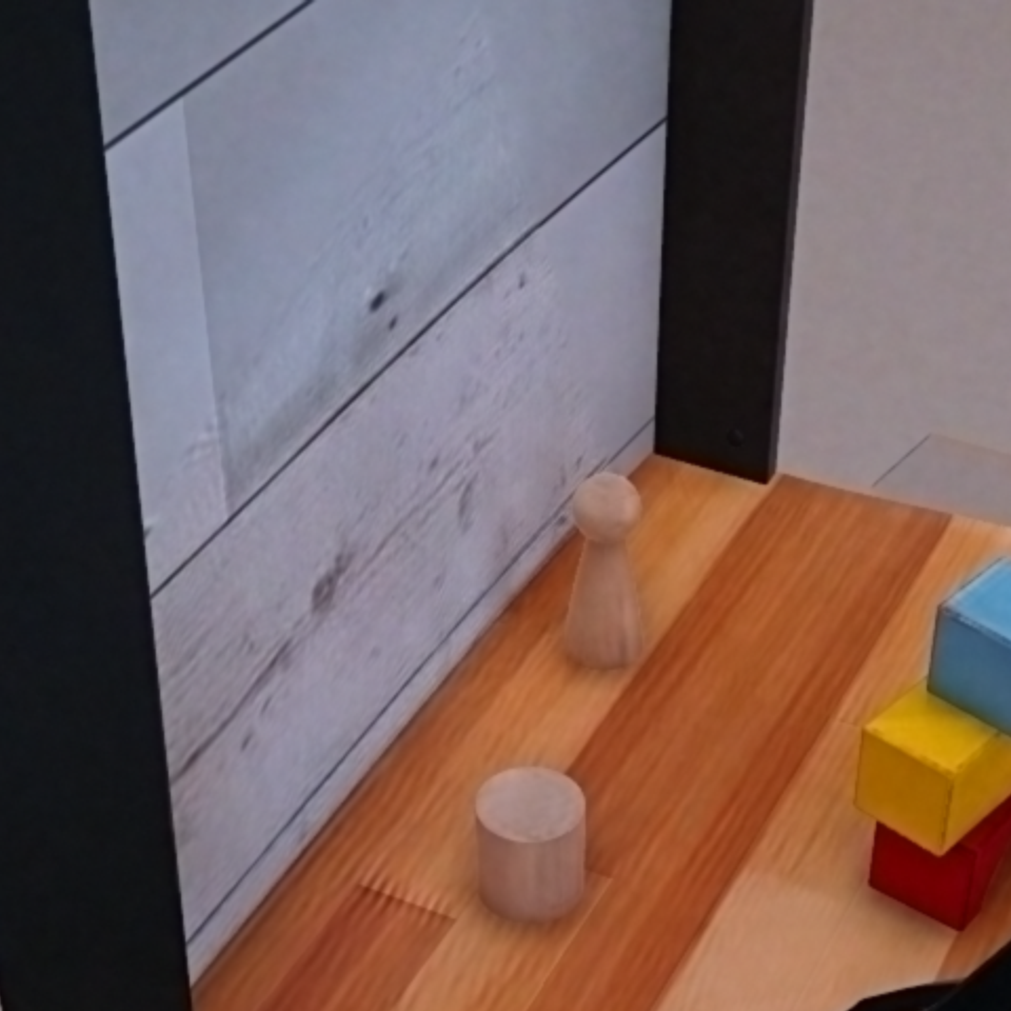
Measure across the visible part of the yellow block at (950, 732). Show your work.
Real size ≈ 3.9 cm
Opposite edges: (912, 688), (1007, 796)
Apparent size = √((1007 − 912)² + (796 − 688)²) = 144 px
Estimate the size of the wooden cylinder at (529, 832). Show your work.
Real size ≈ 4.1 cm
Opposite edges: (529, 766), (529, 924)
Apparent size = 924 − 766 = 158 px
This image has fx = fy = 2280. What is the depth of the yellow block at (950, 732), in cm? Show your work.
Distance = focal length × real size ÷ apparent size = 2280 × 3.9 ÷ 144 = 61.8 cm
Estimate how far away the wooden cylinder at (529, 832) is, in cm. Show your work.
Distance = focal length × real size ÷ apparent size = 2280 × 4.1 ÷ 158 = 59.2 cm
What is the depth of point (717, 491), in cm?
75.3
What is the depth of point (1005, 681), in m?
0.56
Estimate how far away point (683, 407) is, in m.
0.75
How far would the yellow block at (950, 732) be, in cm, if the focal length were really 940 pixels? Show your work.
Distance = focal length × real size ÷ apparent size = 940 × 3.9 ÷ 144 = 25.5 cm
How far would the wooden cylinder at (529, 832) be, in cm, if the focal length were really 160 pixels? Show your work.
Distance = focal length × real size ÷ apparent size = 160 × 4.1 ÷ 158 = 4.2 cm
